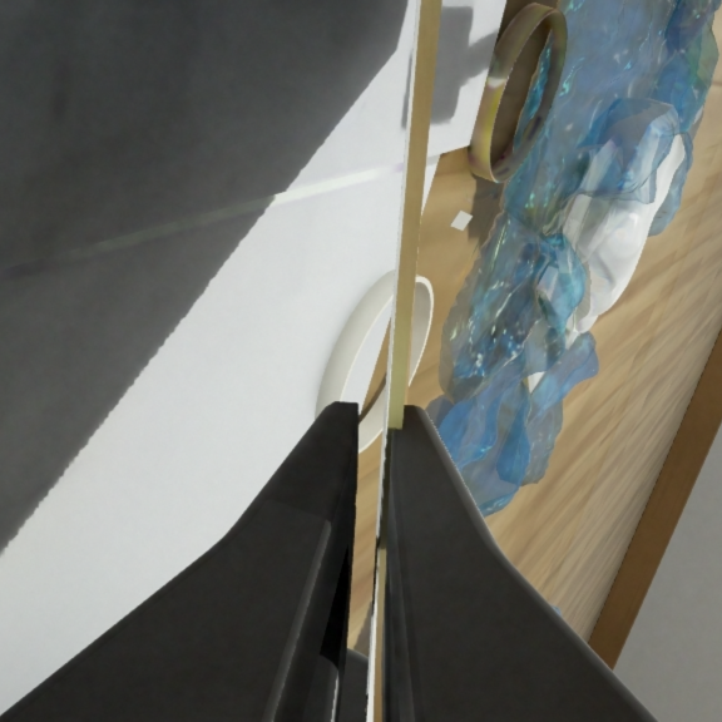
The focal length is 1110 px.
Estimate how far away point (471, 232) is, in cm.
53.1
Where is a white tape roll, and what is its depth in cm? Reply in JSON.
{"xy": [347, 357], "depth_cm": 42.0}
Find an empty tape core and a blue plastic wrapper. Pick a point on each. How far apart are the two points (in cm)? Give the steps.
Empty tape core: at (483, 143), depth ≈ 46.8 cm
Blue plastic wrapper: at (481, 341), depth ≈ 55.3 cm
Difference in the image plane ≈ 8.3 cm
Depth difference = 55.3 − 46.8 = 8.5 cm
Straight-line distance = √(difference in the image plane² + depth difference²) = √(8.3² + 8.5²) = 11.9 cm
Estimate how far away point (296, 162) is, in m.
0.33
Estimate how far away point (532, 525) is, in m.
1.09
